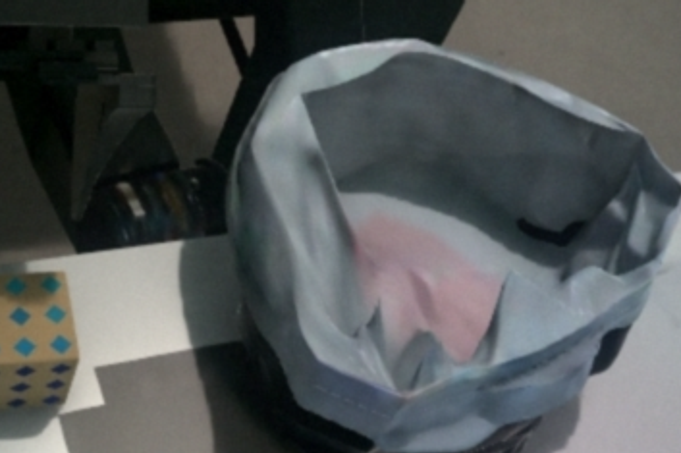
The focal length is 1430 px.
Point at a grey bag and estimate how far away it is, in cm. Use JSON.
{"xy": [357, 243], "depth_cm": 92.7}
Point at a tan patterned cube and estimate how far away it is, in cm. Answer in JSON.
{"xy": [24, 330], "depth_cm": 79.1}
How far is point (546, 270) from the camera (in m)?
1.01
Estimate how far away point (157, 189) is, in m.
1.19
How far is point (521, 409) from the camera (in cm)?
80.9
